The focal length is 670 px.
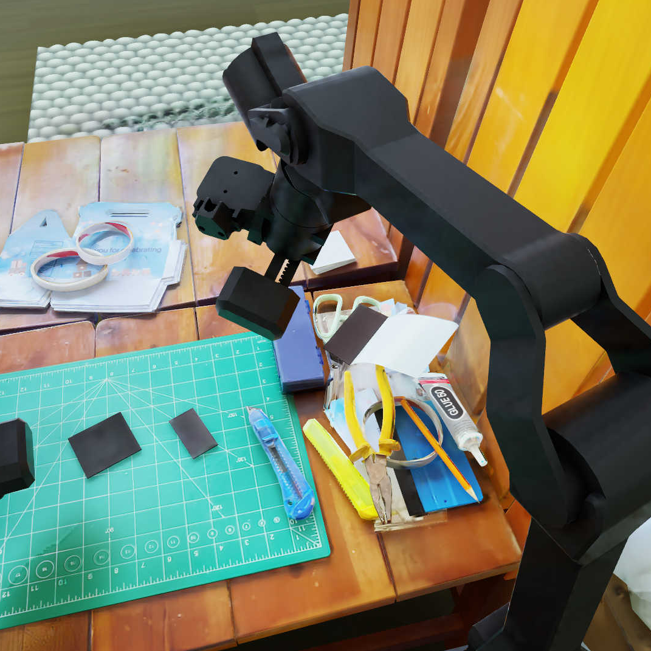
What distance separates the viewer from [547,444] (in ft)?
0.942

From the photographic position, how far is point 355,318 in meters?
0.837

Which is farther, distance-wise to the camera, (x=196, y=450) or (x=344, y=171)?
(x=196, y=450)

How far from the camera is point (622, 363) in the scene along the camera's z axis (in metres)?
0.337

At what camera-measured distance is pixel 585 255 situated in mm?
299

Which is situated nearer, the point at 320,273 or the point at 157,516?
the point at 157,516

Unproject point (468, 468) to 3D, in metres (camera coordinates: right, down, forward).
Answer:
(0.152, 0.151, 0.714)

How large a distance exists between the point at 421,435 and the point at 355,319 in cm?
17.4

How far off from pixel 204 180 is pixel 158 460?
329 mm

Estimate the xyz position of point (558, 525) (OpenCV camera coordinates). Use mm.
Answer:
(103, 88, 300)

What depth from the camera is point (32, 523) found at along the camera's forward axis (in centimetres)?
67.6

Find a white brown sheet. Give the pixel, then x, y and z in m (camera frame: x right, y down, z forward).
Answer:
(412,338), at (0.099, 0.015, 0.759)

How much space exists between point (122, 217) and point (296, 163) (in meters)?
0.629

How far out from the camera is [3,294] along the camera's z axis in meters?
0.870

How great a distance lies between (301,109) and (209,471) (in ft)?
1.457

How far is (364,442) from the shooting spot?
0.717 meters

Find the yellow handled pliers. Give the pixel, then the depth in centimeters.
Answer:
(381, 477), 68.5 centimeters

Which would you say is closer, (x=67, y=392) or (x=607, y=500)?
(x=607, y=500)

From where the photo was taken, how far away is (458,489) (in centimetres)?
69.8
